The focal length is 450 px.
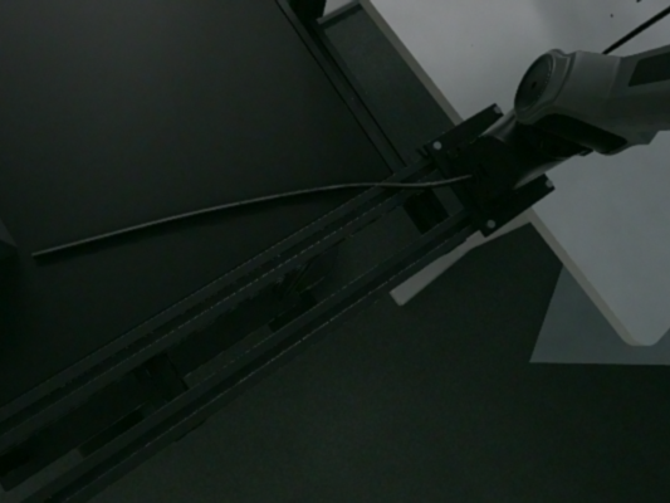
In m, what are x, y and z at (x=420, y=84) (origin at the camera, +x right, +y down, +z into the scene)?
(0.284, -0.552, 1.478)

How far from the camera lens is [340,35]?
145.8 centimetres

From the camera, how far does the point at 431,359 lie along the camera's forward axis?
4.223 feet

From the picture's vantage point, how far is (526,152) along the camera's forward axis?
1.323 ft

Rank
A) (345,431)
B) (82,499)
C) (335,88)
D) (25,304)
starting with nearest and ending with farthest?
(82,499) < (25,304) < (335,88) < (345,431)

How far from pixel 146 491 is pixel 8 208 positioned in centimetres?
91.0

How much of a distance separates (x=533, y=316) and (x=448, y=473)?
0.533 meters

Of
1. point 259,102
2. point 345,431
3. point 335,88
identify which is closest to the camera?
point 259,102

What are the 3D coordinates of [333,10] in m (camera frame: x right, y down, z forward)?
(-0.004, -0.770, 1.435)

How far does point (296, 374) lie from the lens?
1.207 m

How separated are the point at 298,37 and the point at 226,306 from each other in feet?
1.066

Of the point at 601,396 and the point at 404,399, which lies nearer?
the point at 404,399

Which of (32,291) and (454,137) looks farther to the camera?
(454,137)

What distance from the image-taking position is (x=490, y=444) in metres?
1.267

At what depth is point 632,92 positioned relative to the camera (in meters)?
0.293

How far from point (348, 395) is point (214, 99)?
0.934 meters

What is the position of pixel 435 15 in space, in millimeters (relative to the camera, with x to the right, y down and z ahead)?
(140, -327, 618)

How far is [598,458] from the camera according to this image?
132.0cm

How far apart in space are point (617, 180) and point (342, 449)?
3.038ft

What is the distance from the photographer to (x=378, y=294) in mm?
454

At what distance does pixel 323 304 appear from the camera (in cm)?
44.1

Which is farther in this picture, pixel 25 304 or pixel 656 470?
pixel 656 470

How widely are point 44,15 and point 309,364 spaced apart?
955 mm
